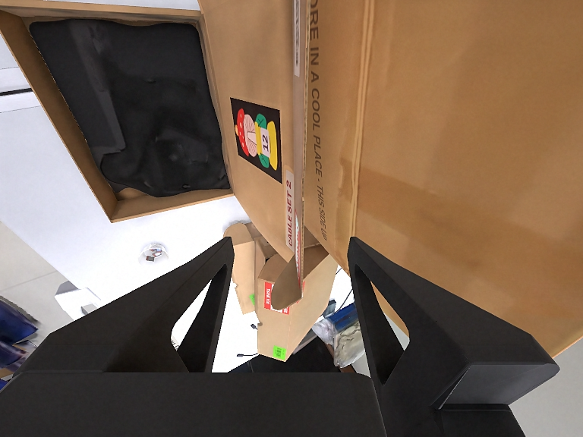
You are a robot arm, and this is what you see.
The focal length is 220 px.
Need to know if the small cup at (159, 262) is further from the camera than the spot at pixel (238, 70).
yep
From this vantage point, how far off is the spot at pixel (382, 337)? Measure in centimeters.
approximately 9.4 cm
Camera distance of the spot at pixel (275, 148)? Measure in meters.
approximately 0.244 m
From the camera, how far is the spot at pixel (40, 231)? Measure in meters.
approximately 0.386 m
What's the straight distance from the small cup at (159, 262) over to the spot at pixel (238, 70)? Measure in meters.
approximately 0.429 m
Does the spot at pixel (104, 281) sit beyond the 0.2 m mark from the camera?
yep
